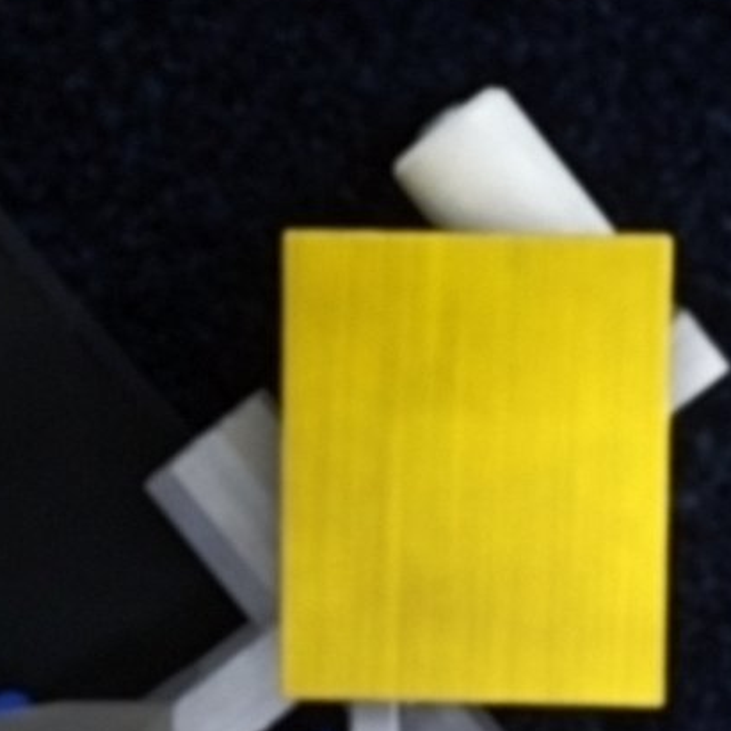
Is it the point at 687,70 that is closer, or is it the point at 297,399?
the point at 297,399

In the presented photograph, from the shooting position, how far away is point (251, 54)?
18.7cm

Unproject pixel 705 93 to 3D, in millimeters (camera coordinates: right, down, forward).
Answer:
(38, -31, 183)

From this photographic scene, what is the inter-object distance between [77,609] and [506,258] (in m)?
0.077

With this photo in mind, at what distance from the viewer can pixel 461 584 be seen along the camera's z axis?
0.154m

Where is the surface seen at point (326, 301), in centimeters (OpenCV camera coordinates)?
(-0.4, -0.6, 15.3)

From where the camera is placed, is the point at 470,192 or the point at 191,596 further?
the point at 191,596

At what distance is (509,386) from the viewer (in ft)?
0.498

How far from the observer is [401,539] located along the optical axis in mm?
154

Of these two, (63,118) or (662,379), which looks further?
(63,118)

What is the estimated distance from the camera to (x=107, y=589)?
0.197 metres

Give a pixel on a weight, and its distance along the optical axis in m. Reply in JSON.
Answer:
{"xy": [452, 360], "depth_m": 0.152}

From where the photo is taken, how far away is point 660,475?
0.152 m

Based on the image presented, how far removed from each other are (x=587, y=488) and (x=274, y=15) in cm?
6.9

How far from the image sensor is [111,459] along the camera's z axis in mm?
194

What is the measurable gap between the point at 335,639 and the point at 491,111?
0.058m

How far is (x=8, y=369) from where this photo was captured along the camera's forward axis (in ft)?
0.634

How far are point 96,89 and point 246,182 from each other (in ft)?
0.066
